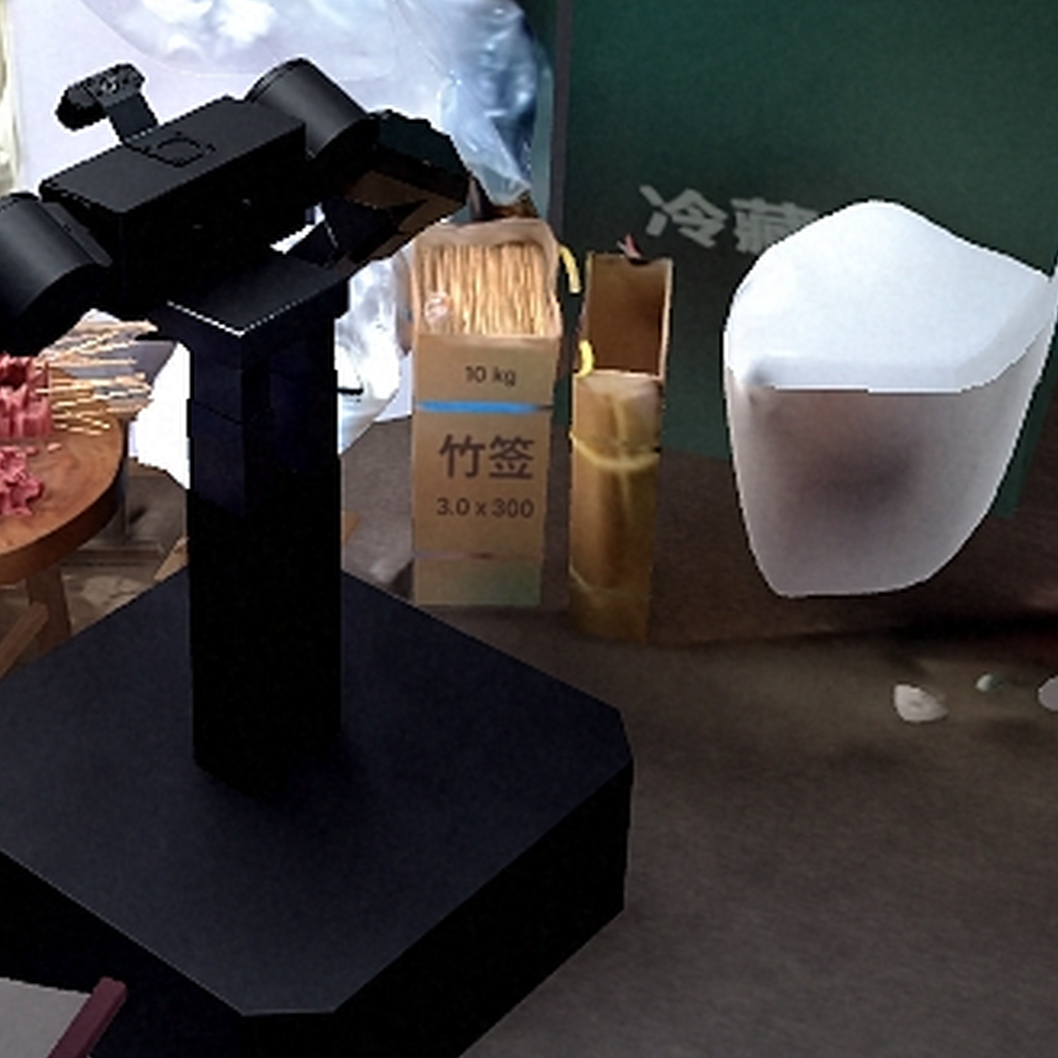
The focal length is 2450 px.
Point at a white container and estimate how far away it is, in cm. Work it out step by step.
Location: (885, 410)
Endpoints: (814, 594), (921, 216)
Size in the image = √((921 − 814)² + (594 − 216)²) = 393 px
Physical size ≈ 51.9 cm
Distance = focal length × physical size ÷ size in the image = 2450 × 51.9 ÷ 393 = 323.5 cm
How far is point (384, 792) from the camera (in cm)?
255.7
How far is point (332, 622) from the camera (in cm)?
256.4
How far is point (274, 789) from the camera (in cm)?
256.7
